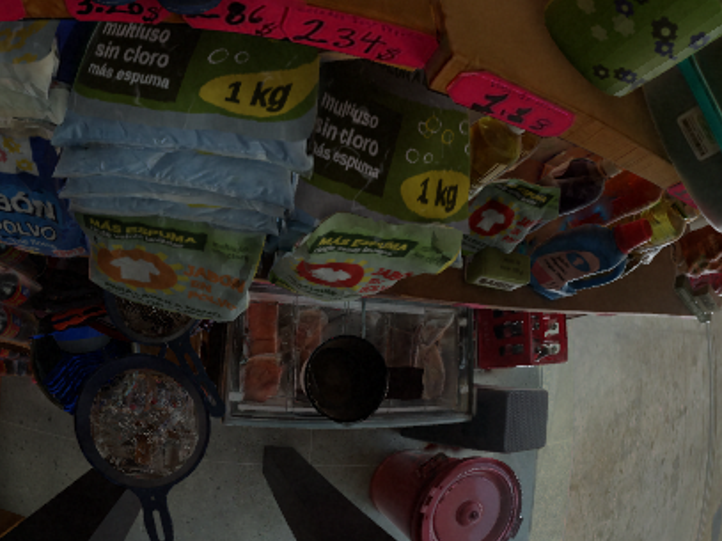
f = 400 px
- depth of the green container at <593, 23>: 139 mm.
- more remote of the spot at pixel <352, 281> and the spot at pixel <714, 295>: The spot at pixel <714, 295>.
- viewer distance to the detergent bag at <348, 274>: 357 mm.
- range the spot at pixel <596, 254> to the blue strainer at <156, 490>: 584 mm.
- est. distance the green container at <593, 23> to the detergent bag at <348, 274>: 274 mm.
